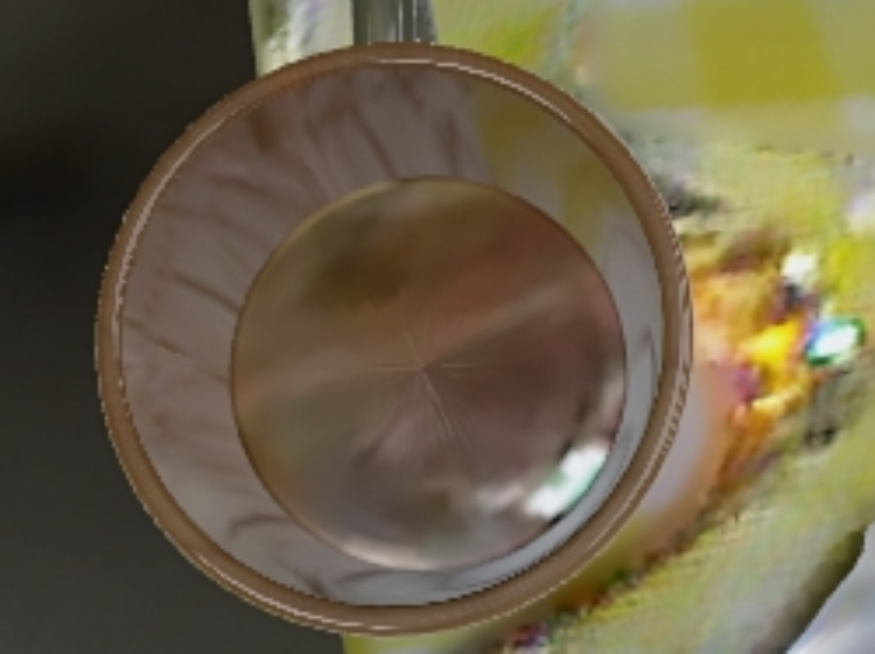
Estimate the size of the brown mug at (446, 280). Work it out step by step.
Physical size ≈ 7.6 cm
Edge pixels: (185, 552), (601, 120)
Size in the image = √((601 - 185)² + (552 - 120)²) = 600 px
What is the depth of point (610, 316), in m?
0.17
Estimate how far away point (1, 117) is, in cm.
107.4
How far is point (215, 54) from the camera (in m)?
1.07
